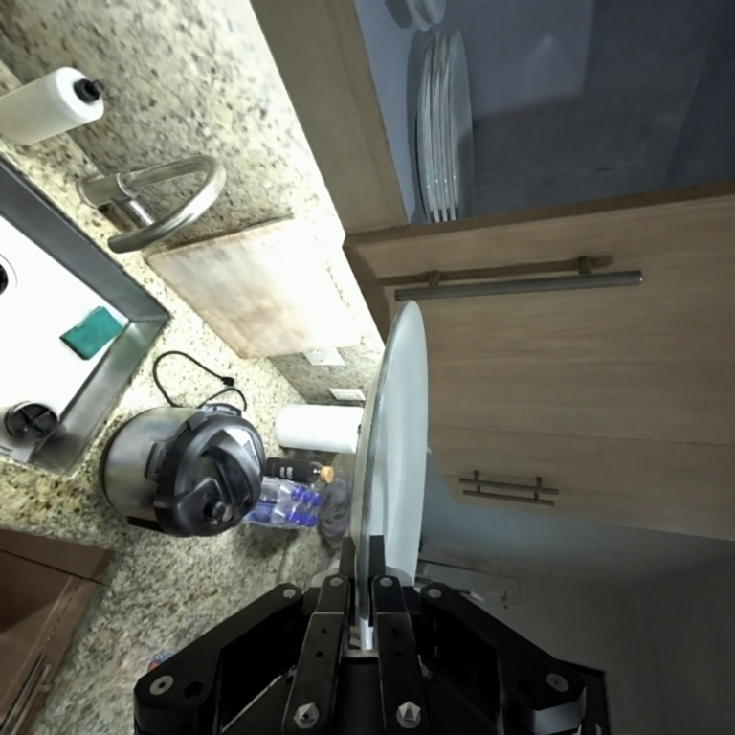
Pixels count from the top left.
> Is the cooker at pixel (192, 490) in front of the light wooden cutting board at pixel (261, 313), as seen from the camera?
yep
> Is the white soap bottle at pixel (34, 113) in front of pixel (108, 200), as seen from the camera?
yep
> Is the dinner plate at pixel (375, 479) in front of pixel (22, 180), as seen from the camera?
yep
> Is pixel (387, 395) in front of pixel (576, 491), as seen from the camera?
yep
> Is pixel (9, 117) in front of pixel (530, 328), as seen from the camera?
nope
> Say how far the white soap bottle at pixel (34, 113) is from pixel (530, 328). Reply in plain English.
Around 74.4cm.
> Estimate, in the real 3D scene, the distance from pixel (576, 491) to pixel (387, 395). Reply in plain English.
It's about 73.3cm.
